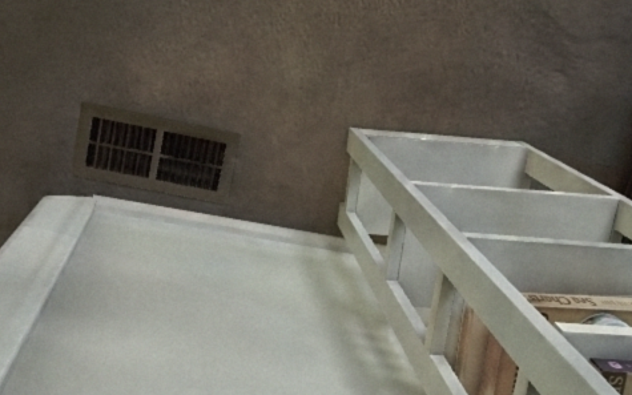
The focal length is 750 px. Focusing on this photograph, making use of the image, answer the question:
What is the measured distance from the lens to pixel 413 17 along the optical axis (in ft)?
4.463

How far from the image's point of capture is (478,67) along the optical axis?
1.400 meters

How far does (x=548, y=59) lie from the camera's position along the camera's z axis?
4.645 ft

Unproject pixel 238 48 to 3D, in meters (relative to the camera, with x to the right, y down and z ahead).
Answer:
(-0.136, -0.259, 1.328)

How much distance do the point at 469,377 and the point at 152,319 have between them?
1.274ft

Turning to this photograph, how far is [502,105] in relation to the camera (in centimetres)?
142.5

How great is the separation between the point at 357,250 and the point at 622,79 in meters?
0.620

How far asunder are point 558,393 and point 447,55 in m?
0.920

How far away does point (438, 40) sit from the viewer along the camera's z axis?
1377 millimetres

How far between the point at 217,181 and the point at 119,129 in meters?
0.198

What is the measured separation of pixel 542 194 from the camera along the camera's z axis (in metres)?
1.058

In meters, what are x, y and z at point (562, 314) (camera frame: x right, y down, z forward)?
(0.254, 0.122, 0.786)

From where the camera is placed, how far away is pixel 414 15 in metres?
1.359

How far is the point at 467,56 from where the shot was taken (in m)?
1.392

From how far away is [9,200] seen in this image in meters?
1.332

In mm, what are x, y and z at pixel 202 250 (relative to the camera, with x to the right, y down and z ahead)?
(-189, 89, 1239)
